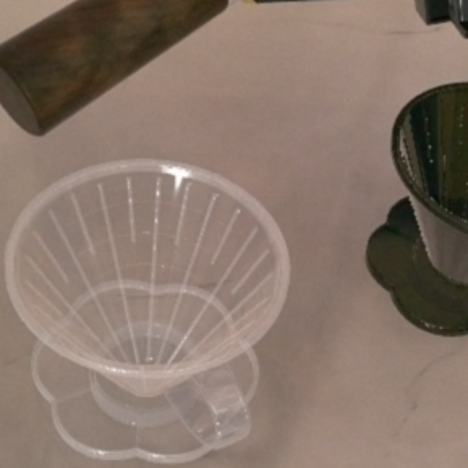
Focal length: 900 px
The breadth of the clear dripper located at (104, 227) is about 3.7 inches.
From the lens, the clear carafe located at (78, 57) is about 8.2 inches away.
The depth of the clear dripper located at (104, 227) is 14.8 inches.
